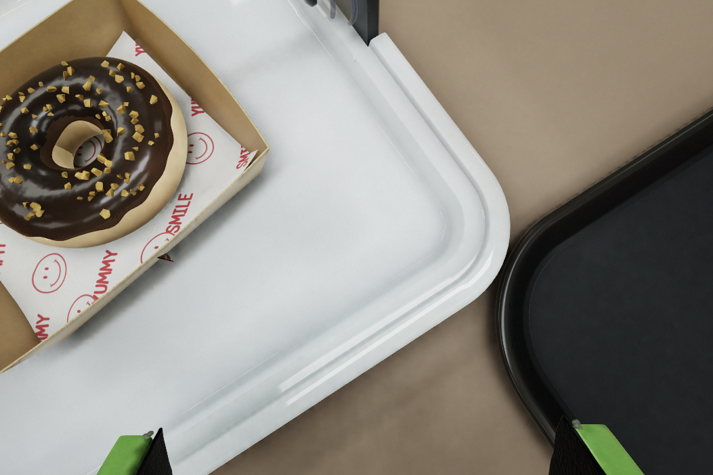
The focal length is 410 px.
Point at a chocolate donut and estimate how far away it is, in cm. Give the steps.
Pixel: (38, 158)
Endpoints: (41, 71), (124, 236)
Apparent size = sqrt((124 - 41)^2 + (236 - 71)^2) = 185 px
Physical size: about 8.8 cm
Depth = focal length * physical size / apparent size = 410 * 8.8 / 185 = 19.5 cm
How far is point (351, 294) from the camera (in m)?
0.193
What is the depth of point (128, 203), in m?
0.178
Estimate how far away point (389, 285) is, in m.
0.192
